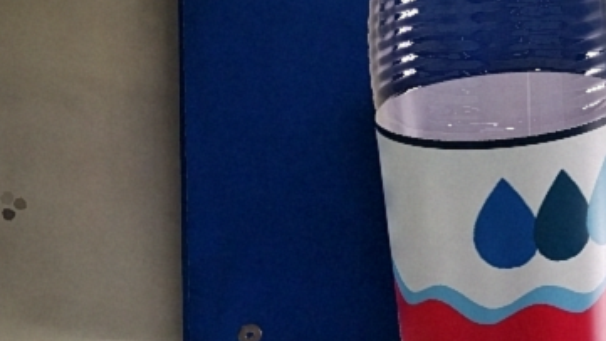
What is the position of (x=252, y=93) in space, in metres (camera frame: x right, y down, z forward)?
(-0.013, -0.020, 0.253)

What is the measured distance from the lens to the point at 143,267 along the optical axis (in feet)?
0.921

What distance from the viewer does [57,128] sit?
26.2 centimetres

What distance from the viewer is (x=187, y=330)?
0.944 feet

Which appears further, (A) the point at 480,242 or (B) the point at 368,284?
(B) the point at 368,284

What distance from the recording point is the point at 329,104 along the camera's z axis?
0.259 meters

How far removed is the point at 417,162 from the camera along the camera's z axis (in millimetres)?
218

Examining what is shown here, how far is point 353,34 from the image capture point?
25.5cm

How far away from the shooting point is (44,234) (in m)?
0.271

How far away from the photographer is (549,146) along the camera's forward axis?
207 millimetres

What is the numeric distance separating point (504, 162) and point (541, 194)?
0.46 inches

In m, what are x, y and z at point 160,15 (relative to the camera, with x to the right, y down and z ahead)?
(-0.038, -0.041, 0.258)

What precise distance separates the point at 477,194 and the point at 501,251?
0.015m

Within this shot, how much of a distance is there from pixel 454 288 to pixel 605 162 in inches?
1.82

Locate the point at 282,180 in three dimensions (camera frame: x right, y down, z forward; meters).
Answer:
(-0.006, 0.003, 0.262)

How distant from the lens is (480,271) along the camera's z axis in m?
0.218

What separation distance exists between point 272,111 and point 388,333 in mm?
78

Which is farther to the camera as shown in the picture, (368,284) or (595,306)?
(368,284)

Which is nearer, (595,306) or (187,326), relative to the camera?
(595,306)

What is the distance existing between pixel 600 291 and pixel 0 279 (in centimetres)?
16.6
